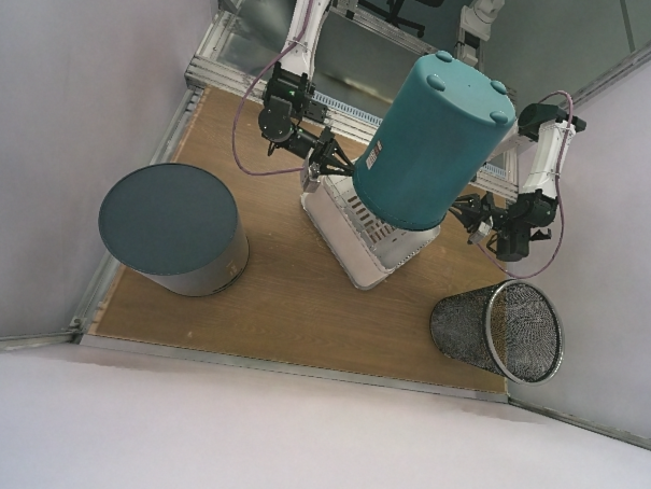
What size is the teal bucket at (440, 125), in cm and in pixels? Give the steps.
True size ≈ 32.6 cm
Edges: (386, 223), (478, 71)
Size in the image = √((478 − 386)² + (223 − 71)²) = 178 px
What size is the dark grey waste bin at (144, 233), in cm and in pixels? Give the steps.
True size ≈ 29.9 cm
Edges: (113, 187), (247, 264)
Size in the image = √((247 − 113)² + (264 − 187)²) = 155 px
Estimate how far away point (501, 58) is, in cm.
184.2
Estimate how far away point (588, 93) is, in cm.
100.5
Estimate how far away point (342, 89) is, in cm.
102.6
